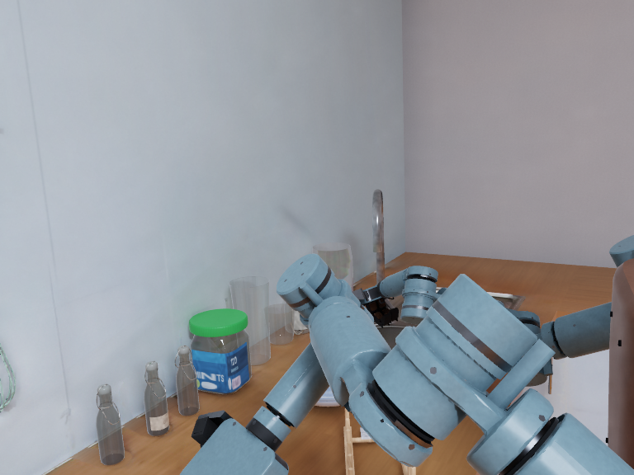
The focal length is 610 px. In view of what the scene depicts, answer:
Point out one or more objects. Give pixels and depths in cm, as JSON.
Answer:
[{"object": "swing top bottle", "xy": [111, 445], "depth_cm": 114.1}, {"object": "light wooden dish rack", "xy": [348, 430], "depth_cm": 111.5}]

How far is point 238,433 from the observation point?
66.3cm

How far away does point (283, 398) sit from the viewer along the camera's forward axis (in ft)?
2.15

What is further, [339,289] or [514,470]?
[339,289]

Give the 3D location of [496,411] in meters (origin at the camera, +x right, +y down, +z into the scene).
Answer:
(0.126, 0.122, 0.425)

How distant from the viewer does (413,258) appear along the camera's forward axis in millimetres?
2595

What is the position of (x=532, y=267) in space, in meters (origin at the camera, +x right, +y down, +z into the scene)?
(0.839, 0.118, 2.371)

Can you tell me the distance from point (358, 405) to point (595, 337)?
2.659ft

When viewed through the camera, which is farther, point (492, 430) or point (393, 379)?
point (393, 379)

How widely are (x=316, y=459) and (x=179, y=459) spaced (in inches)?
10.32

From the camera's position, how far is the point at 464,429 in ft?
4.00

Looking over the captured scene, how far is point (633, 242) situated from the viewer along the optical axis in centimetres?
105.3

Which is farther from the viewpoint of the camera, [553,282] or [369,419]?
[553,282]

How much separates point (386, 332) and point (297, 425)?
3.846 ft

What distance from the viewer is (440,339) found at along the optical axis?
1.448ft

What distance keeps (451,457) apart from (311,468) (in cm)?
26.1

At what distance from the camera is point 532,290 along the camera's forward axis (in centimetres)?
208.4

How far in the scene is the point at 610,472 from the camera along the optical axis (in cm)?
39.7
